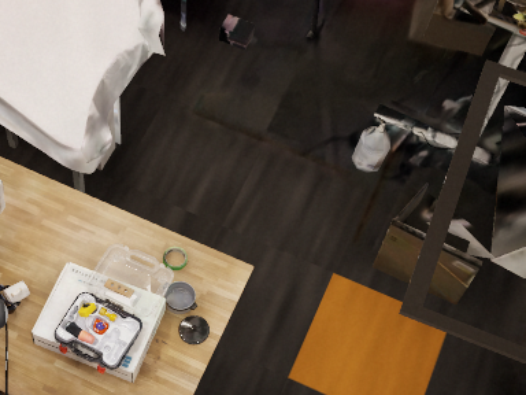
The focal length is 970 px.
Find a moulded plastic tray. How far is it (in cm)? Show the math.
Position in the image: (118, 333)
Edges: (67, 313), (128, 347)
Span in the image = sqrt((128 - 67)^2 + (347 - 313)^2) = 70 px
Actual span ≈ 26.9 cm
Distance = focal length * actual span / span in the image = 970 * 26.9 / 70 = 372.8 cm
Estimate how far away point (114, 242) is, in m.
4.03
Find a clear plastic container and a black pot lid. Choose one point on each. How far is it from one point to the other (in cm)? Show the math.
Clear plastic container: pixel (143, 274), depth ≈ 382.9 cm
Black pot lid: pixel (189, 329), depth ≈ 382.1 cm
Offset in the image plane ≈ 28.3 cm
Depth offset = 382.9 - 382.1 = 0.8 cm
Straight-line distance = sqrt(offset in the image plane^2 + depth offset^2) = sqrt(28.3^2 + 0.8^2) = 28.3 cm
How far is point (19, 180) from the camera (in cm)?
416.4
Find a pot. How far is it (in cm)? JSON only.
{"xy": [176, 292], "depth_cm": 391.3}
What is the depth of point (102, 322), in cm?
367.1
